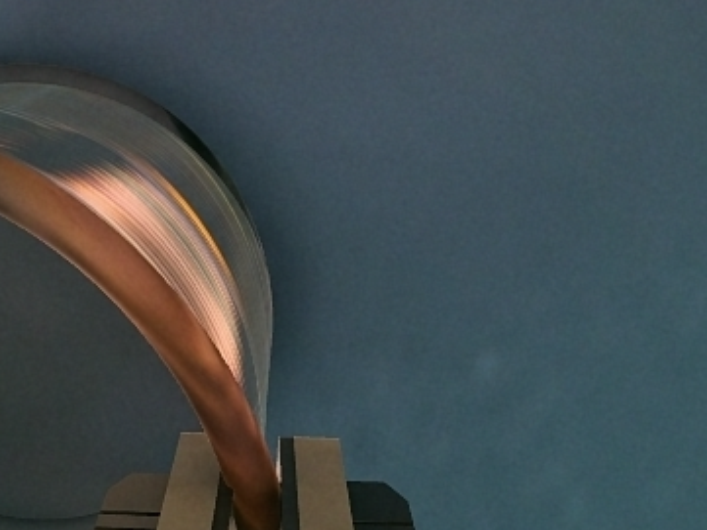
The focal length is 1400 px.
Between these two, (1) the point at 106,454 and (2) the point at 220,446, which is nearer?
(2) the point at 220,446

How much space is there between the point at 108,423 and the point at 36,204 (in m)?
0.110

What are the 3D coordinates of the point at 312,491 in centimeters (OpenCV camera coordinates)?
(-0.4, 2.3, 13.8)

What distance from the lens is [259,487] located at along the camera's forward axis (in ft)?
0.450

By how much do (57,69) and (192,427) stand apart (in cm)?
6.3

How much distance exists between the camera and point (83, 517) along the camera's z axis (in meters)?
0.238

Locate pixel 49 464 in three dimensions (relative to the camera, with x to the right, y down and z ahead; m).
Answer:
(-0.052, 0.034, 0.236)

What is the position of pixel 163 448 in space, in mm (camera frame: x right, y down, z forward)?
(-32, 31, 235)

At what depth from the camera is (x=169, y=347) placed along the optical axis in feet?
0.437

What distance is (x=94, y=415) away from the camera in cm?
23.4

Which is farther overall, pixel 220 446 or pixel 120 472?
pixel 120 472

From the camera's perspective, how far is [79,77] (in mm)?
220

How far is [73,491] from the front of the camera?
23.7cm

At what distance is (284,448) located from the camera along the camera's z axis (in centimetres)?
14.9

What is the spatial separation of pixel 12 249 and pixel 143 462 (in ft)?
0.140

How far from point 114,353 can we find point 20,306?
0.057 ft

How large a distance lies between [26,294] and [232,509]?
0.105 m

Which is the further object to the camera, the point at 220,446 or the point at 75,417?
the point at 75,417

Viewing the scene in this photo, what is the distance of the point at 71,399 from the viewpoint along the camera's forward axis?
0.233m

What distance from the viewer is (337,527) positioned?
130 mm
